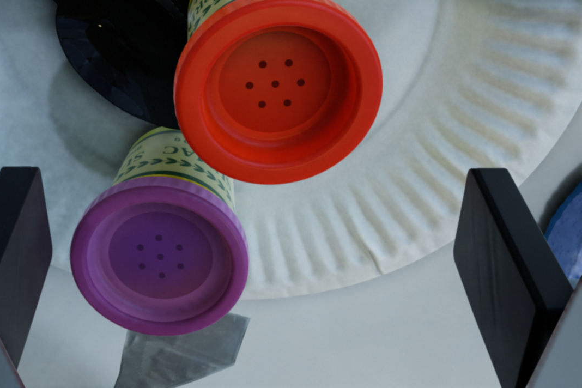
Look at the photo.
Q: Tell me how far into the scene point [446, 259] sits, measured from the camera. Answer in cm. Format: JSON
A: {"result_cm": 28.3}
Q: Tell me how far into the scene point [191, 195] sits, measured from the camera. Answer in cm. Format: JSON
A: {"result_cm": 20.7}
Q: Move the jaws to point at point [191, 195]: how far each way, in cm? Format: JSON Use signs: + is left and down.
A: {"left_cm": 1.5, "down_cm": 3.2}
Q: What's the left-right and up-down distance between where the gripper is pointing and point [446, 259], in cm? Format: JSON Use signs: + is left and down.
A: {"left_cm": -7.5, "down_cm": 9.7}
